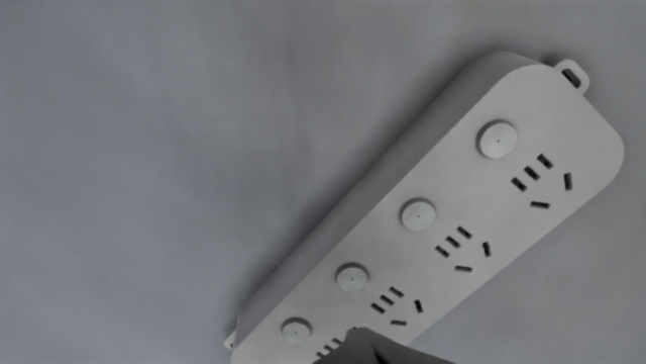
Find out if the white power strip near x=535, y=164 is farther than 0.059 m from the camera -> Yes
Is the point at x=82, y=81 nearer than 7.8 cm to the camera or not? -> No
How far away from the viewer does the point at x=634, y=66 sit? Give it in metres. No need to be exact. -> Approximately 0.15 m.
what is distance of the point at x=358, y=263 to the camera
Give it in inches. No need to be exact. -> It's about 6 in away.
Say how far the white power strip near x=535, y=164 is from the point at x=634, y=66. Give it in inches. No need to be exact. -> Roughly 3 in in a straight line.
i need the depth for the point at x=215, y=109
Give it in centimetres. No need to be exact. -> Approximately 16 cm.
